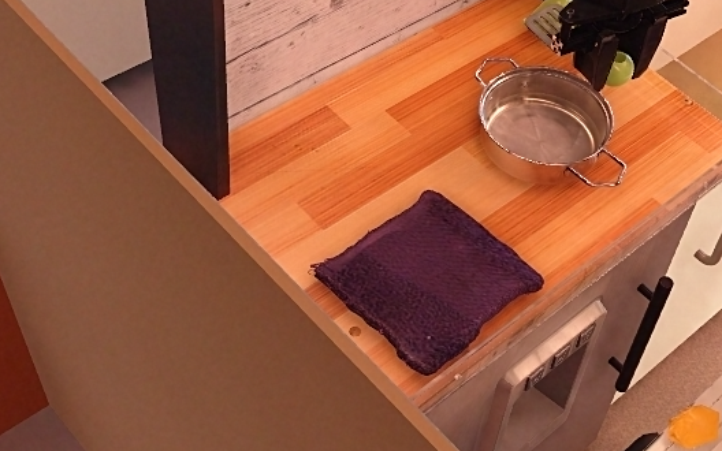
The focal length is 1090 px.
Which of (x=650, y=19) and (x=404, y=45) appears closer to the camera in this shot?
(x=650, y=19)

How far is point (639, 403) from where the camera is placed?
4.061 ft

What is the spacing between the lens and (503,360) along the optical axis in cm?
77.5

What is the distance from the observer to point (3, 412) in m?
1.174

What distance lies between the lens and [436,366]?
650mm

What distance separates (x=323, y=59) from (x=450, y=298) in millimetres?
216

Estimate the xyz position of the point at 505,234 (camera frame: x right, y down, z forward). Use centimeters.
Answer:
(9.7, 0.6, 73.0)

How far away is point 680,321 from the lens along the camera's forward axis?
1.178 metres

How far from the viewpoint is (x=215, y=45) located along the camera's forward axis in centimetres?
63.7

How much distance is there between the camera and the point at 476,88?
0.816m

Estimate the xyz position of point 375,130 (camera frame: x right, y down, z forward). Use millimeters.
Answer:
(11, -68, 785)

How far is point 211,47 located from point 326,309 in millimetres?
174

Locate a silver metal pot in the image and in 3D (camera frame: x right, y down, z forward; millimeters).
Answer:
(553, 137), at (140, -64, 785)

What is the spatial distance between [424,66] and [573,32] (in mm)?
196

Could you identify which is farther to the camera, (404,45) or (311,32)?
(404,45)

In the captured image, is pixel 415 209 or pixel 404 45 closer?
pixel 415 209

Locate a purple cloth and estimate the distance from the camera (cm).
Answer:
[409,283], 68.6 cm

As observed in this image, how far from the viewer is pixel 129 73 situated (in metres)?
1.540

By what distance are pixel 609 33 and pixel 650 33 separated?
0.035 meters
